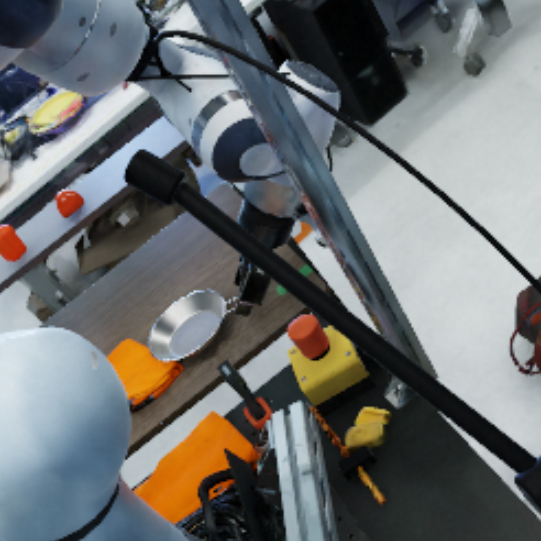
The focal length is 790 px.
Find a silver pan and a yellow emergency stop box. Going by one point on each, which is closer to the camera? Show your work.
Silver pan: at (174, 341), depth: about 121.2 cm
Yellow emergency stop box: at (322, 374), depth: about 87.2 cm
Depths: 87.2 < 121.2
Closer to the camera: yellow emergency stop box
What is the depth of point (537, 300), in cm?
172.0
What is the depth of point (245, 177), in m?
0.900
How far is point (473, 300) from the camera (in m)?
1.981
